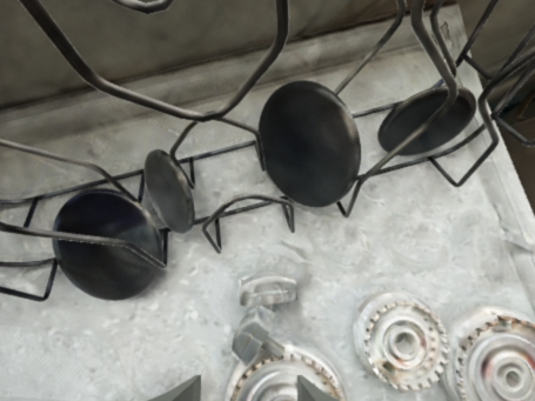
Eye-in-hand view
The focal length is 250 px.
end effector advance needed to reach the large black burner cap at 301,148:
4 centimetres.
L/R offset from the fingertips to the large black burner cap at 301,148:
Right 4 centimetres.
sideways alignment to point 77,322:
Left 15 centimetres.
